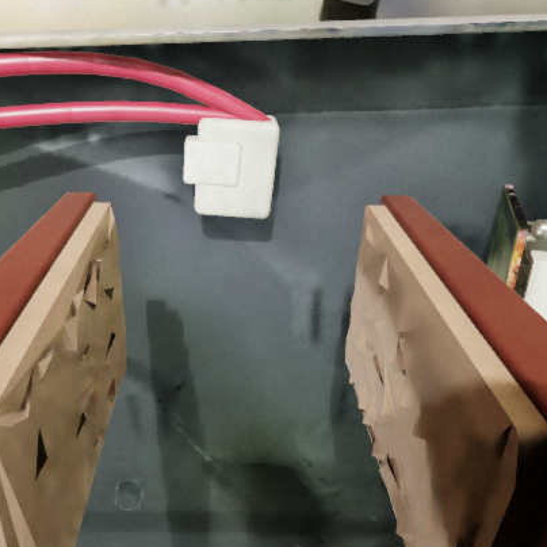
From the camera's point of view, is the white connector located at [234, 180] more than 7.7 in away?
no
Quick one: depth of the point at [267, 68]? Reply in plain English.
Estimated at 3.5 in.
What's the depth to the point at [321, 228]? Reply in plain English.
Maybe 4.0 in.
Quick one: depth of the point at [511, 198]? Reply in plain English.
Its depth is about 3.7 in.
